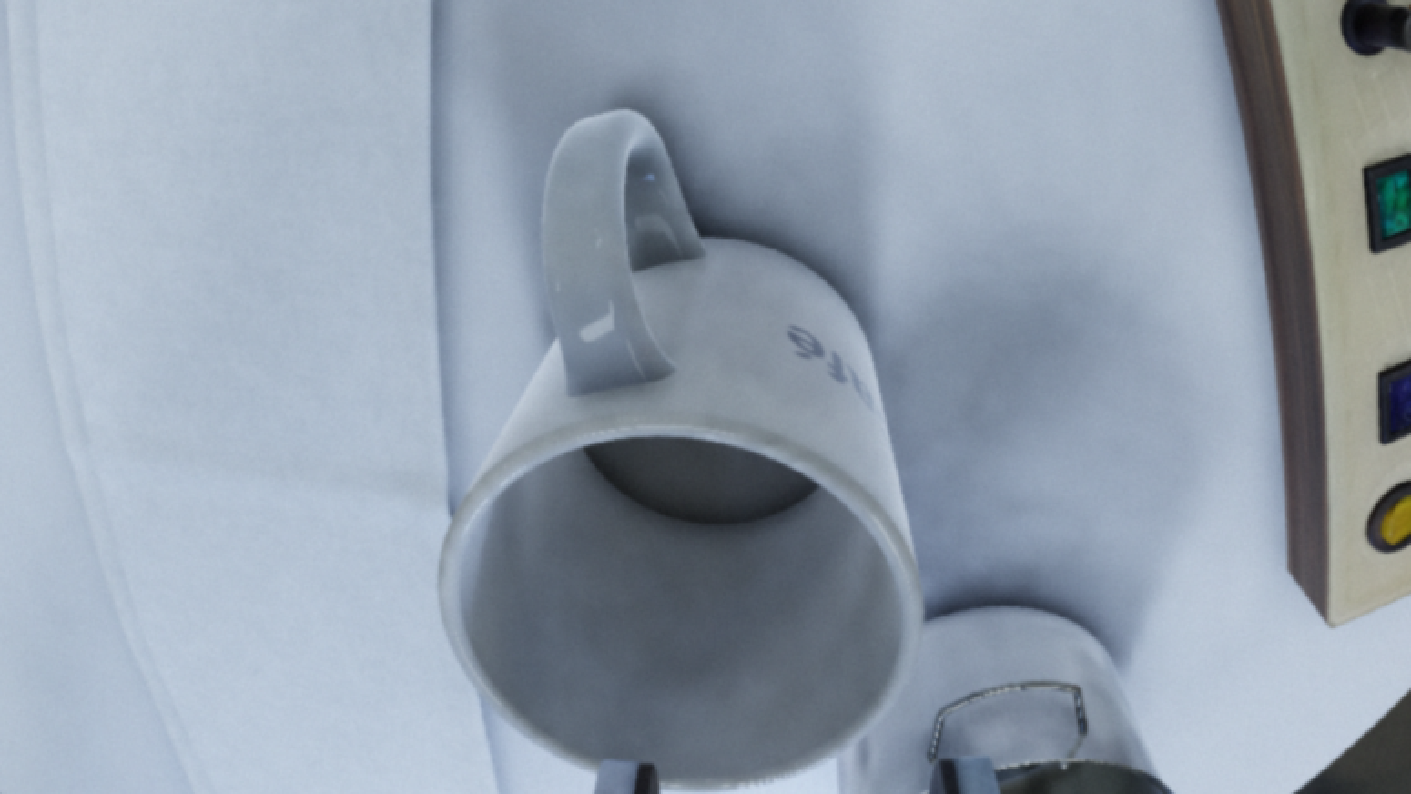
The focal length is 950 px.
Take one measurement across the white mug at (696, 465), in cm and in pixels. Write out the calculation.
Actual size ≈ 6.8 cm
Edges: (511, 413), (908, 525)
Size in the image = sqrt((908 - 511)^2 + (525 - 413)^2) = 412 px
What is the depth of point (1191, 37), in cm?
21.0
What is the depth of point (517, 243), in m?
0.228
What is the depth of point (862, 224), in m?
0.226
